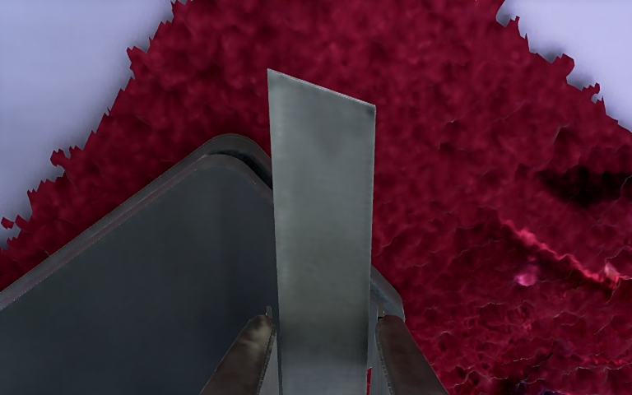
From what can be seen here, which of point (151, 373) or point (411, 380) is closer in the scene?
point (411, 380)

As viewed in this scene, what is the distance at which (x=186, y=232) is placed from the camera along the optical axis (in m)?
0.169

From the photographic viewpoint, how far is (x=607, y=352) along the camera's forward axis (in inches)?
8.34

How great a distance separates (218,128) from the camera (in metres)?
0.170

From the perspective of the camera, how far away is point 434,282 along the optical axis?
197mm

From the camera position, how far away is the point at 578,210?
0.605ft

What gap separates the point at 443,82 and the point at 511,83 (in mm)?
15

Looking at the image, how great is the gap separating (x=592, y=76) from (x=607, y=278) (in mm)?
58

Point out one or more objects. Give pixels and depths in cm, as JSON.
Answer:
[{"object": "grey metal blade", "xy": [315, 261], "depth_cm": 12.3}]

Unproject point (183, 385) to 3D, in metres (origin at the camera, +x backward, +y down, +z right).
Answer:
(-0.196, 0.049, -0.034)

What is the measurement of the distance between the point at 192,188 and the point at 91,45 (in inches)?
1.49

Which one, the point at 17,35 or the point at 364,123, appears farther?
the point at 17,35

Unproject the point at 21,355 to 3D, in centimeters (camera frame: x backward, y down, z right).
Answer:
(-18.9, 4.0, -7.4)

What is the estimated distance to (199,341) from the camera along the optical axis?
0.616 feet

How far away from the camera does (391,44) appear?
16.0 centimetres

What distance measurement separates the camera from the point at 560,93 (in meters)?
0.166

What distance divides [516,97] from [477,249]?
44 mm
